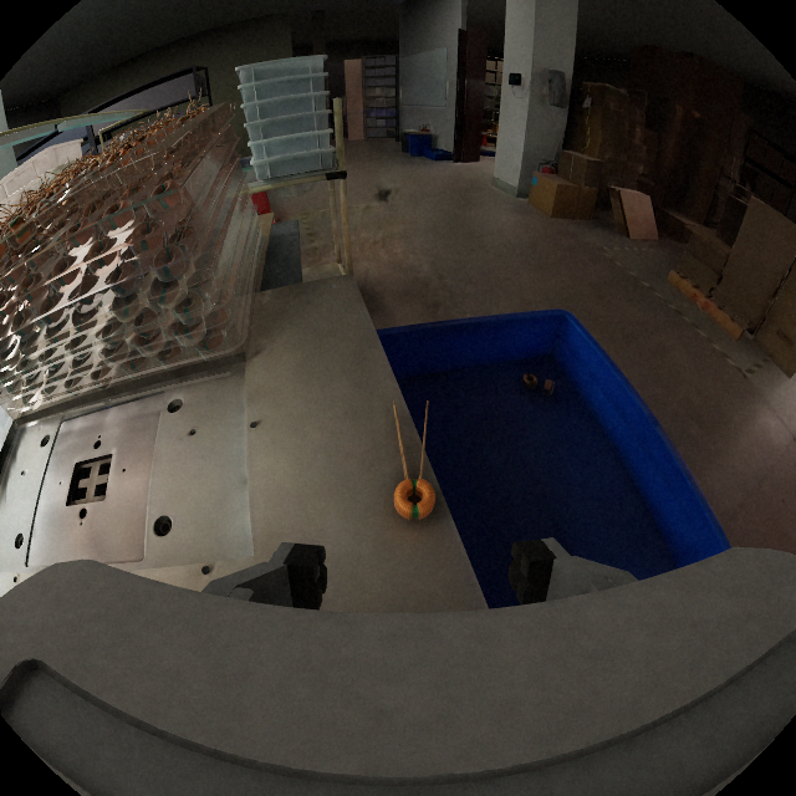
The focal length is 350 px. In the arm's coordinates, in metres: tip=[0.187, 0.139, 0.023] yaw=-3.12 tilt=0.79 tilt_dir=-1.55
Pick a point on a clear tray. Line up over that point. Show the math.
Clear tray: at (163, 161)
Where the gripper would land: (414, 586)
Gap right in the image ≈ -0.139 m
Gap up in the image ≈ 0.158 m
Image right, in the arm's axes = (cos(yaw), sin(yaw)) = (cos(-3.12), sin(-3.12)) = (-1.000, -0.022)
Image up, in the arm's axes = (-sin(yaw), cos(yaw)) = (0.022, -1.000)
Move = gap right × image right + gap up × image up = -0.139 × (-1.000, -0.022) + 0.158 × (0.022, -1.000) = (0.142, -0.155) m
Target = tip + move = (0.187, 0.139) + (0.142, -0.155) = (0.329, -0.016) m
Distance to move = √(0.142² + (-0.155)²) = 0.210 m
Lined up to begin with (within 0.02 m)? 0.210 ≥ 0.02, so no
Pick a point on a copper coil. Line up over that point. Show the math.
Copper coil: at (421, 488)
Where the gripper would land: (414, 586)
Gap right in the image ≈ 0.004 m
Gap up in the image ≈ 0.048 m
Image right, in the arm's axes = (cos(yaw), sin(yaw)) = (cos(-3.12), sin(-3.12)) = (-1.000, -0.022)
Image up, in the arm's axes = (-sin(yaw), cos(yaw)) = (0.022, -1.000)
Move = gap right × image right + gap up × image up = 0.004 × (-1.000, -0.022) + 0.048 × (0.022, -1.000) = (-0.003, -0.048) m
Target = tip + move = (0.187, 0.139) + (-0.003, -0.048) = (0.184, 0.091) m
Distance to move = √((-0.003)² + (-0.048)²) = 0.048 m
Lined up to begin with (within 0.02 m)? 0.048 ≥ 0.02, so no
